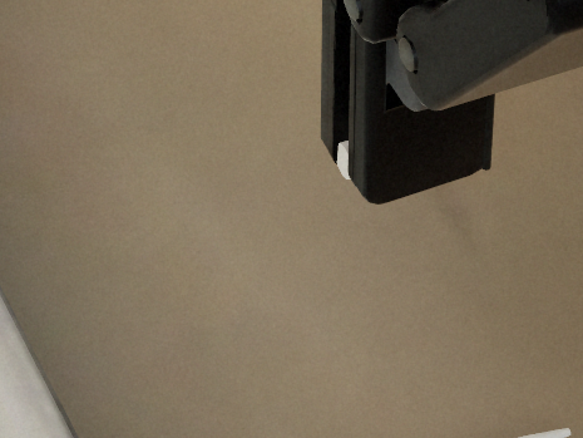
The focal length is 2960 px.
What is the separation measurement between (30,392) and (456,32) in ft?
0.339

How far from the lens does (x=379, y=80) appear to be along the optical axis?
0.433 meters

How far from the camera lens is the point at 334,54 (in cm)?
44.0

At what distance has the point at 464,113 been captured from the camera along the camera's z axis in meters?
0.446

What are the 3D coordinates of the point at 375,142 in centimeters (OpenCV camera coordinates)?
(1.3, -1.1, 44.2)

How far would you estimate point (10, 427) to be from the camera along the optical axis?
0.450m

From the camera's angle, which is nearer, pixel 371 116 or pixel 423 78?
pixel 423 78

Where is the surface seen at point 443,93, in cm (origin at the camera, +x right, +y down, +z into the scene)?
(2.0, -1.7, 39.6)

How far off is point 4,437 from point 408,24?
102 millimetres

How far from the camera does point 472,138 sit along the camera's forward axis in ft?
1.479

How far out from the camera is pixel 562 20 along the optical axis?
35.4 centimetres

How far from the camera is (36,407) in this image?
448mm

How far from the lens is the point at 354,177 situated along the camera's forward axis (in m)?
0.452

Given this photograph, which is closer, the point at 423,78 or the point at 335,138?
the point at 423,78

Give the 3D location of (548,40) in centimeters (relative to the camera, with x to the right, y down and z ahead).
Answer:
(3.1, -2.2, 35.9)

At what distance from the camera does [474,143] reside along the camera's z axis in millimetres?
452

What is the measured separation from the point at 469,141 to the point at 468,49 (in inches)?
2.75
